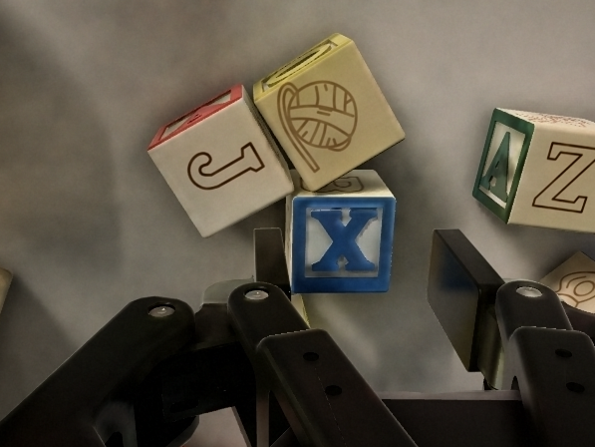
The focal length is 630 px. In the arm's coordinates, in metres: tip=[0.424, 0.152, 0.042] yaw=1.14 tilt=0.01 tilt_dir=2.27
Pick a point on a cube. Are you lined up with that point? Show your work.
Cube: pixel (215, 149)
Spot straight below the gripper: (347, 249)
Gap right in the picture ≈ -0.038 m
Gap up in the picture ≈ 0.029 m
Picture right, in the arm's axes = (cos(yaw), sin(yaw)) = (cos(1.14), sin(1.14)) = (0.418, 0.909)
Picture up, in the arm's axes = (-sin(yaw), cos(yaw)) = (-0.909, 0.418)
Move = gap right * picture right + gap up * picture up = -0.038 * (0.418, 0.909) + 0.029 * (-0.909, 0.418) = (-0.042, -0.022) m
Goal = tip + move = (0.424, 0.152) + (-0.042, -0.022) = (0.382, 0.130) m
Distance to move = sqrt((-0.042)^2 + (-0.022)^2) = 0.047 m
Lined up (within 0.02 m)? 0.047 >= 0.02, so no
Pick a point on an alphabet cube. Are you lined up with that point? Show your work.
Alphabet cube: pixel (312, 103)
Spot straight below the gripper: (347, 249)
Gap right in the picture ≈ -0.012 m
Gap up in the picture ≈ 0.042 m
Picture right, in the arm's axes = (cos(yaw), sin(yaw)) = (cos(1.14), sin(1.14)) = (0.418, 0.909)
Picture up, in the arm's axes = (-sin(yaw), cos(yaw)) = (-0.909, 0.418)
Move = gap right * picture right + gap up * picture up = -0.012 * (0.418, 0.909) + 0.042 * (-0.909, 0.418) = (-0.043, 0.007) m
Goal = tip + move = (0.424, 0.152) + (-0.043, 0.007) = (0.381, 0.159) m
Distance to move = sqrt((-0.043)^2 + 0.007^2) = 0.044 m
Lined up (within 0.02 m)? 0.044 >= 0.02, so no
